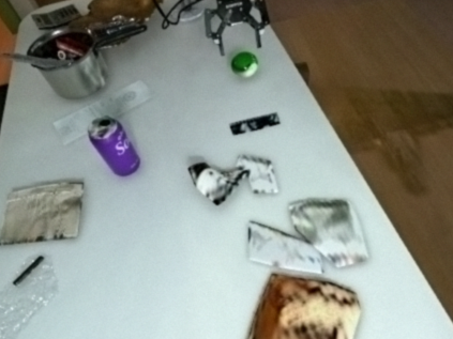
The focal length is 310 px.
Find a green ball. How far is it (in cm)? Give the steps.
Position in the image: (244, 67)
Edges: (231, 64), (258, 64)
Size in the image = 258 - 231 = 27 px
True size ≈ 6.4 cm
Depth = focal length · true size / size in the image = 310 · 6.4 / 27 = 73.5 cm
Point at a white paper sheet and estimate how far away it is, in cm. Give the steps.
Position in the image: (124, 101)
Edges: (59, 133), (149, 88)
Size in the image = √((149 - 59)² + (133 - 88)²) = 101 px
True size ≈ 24.6 cm
Depth = focal length · true size / size in the image = 310 · 24.6 / 101 = 75.5 cm
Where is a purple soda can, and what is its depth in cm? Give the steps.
Position in the image: (124, 164)
Edges: (97, 117), (129, 174)
Size in the image = √((129 - 97)² + (174 - 117)²) = 65 px
True size ≈ 12.7 cm
Depth = focal length · true size / size in the image = 310 · 12.7 / 65 = 60.6 cm
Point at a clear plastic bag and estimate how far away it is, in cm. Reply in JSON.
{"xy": [38, 293], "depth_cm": 54.4}
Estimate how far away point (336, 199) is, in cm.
58.3
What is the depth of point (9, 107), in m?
0.828
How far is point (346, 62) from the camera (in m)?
1.849
